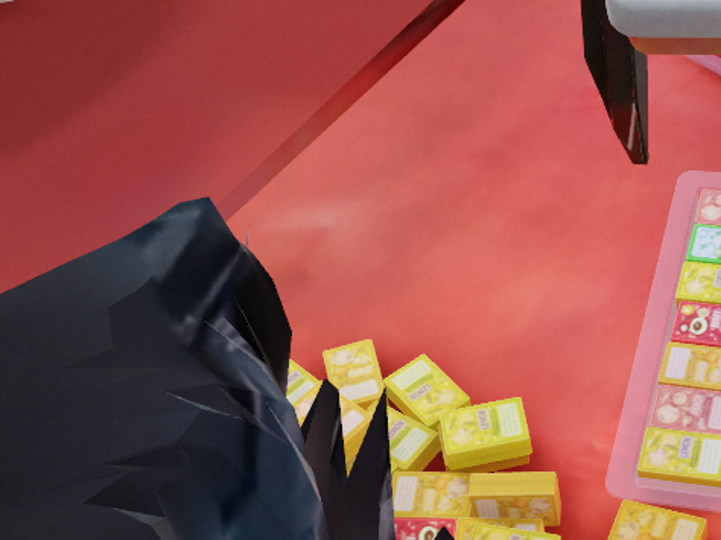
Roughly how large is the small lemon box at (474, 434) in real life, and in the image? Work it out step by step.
Actual span ~ 2.5 cm
Edge pixels: (444, 441), (527, 424)
Span in the image = sqrt((527 - 444)**2 + (441 - 424)**2) = 85 px
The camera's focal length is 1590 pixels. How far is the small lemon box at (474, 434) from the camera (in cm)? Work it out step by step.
Distance = focal length * actual span / span in the image = 1590 * 2.5 / 85 = 46.8 cm
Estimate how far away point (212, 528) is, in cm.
37.3
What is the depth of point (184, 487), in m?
0.360
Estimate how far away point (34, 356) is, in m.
0.364
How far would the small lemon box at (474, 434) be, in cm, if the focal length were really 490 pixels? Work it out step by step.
Distance = focal length * actual span / span in the image = 490 * 2.5 / 85 = 14.4 cm
